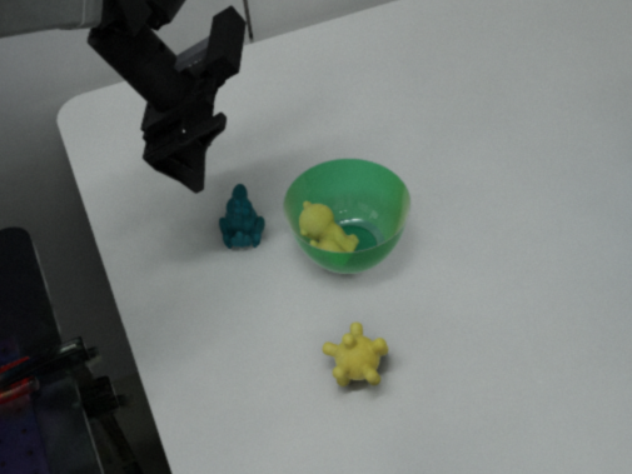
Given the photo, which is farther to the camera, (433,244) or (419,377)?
(433,244)

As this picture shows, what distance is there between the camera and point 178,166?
3.451 feet

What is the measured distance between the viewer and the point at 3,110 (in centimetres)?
139.8

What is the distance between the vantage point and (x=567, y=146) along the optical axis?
1.28m

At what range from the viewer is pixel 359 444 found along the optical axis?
1025 millimetres

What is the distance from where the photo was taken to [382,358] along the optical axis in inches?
43.01

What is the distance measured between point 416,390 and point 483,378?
0.255ft

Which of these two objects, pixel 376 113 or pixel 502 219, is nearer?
pixel 502 219

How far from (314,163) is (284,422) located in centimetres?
39.4

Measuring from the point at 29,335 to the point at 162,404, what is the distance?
0.17 meters

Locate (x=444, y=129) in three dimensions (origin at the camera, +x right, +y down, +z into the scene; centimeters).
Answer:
(17.9, -15.0, 132.2)

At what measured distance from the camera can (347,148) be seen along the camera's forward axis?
1312 mm

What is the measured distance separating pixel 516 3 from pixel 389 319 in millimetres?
633

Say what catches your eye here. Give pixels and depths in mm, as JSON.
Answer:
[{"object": "yellow spiky toy", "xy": [363, 363], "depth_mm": 1035}, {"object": "dark teal toy", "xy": [242, 215], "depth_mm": 1182}, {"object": "green bowl", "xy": [364, 186], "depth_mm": 1203}]

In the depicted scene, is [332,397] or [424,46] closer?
[332,397]

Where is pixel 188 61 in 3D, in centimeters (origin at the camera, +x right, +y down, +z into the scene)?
(-13.2, -18.1, 99.2)

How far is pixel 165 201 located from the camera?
4.174 feet

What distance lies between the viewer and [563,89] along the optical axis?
1.36 m
